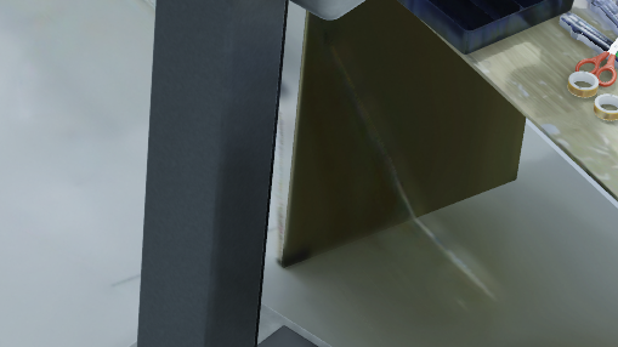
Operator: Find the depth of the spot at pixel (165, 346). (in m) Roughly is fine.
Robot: around 3.3 m
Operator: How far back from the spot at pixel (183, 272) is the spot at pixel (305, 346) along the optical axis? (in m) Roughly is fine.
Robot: around 0.5 m
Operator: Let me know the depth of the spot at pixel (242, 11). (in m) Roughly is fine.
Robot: around 3.0 m
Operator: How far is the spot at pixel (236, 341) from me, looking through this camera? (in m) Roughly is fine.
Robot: around 3.3 m
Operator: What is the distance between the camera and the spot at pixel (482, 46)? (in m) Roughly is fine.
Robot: around 3.4 m
